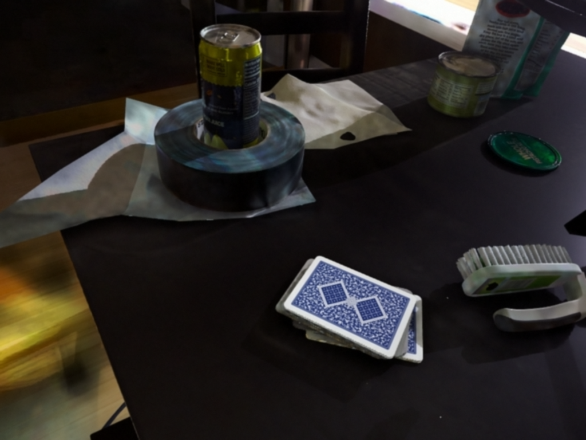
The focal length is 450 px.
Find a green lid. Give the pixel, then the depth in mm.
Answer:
(531, 152), 568 mm

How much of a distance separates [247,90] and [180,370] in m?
0.249

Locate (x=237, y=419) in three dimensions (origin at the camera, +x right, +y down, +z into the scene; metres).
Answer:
(-0.036, 0.129, 0.293)

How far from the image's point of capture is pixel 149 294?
0.363 m

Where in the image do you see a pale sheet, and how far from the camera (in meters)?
(96,176), 0.450 meters

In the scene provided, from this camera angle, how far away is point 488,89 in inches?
24.23

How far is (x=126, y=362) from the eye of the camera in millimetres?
317

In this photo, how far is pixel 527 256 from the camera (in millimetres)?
377

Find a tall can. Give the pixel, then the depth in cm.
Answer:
(226, 77), 40.4 cm

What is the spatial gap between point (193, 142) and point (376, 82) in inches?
14.68

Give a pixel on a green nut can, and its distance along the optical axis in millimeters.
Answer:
(455, 94), 619 millimeters

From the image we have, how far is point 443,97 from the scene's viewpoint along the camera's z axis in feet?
2.070

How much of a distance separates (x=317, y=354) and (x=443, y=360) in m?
0.094

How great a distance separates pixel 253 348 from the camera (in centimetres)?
33.3

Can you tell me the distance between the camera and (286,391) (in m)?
0.310

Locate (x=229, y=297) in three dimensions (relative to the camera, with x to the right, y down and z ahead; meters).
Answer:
(-0.051, 0.063, 0.367)

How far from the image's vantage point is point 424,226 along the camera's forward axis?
452 millimetres

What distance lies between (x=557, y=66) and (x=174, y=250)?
780 mm

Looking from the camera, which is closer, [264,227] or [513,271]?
[513,271]

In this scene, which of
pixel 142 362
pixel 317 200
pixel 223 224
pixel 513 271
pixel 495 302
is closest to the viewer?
pixel 142 362

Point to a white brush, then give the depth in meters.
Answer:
(525, 275), 0.363 meters

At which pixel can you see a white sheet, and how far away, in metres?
[315,111], 0.608 metres

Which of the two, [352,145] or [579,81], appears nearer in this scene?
[352,145]
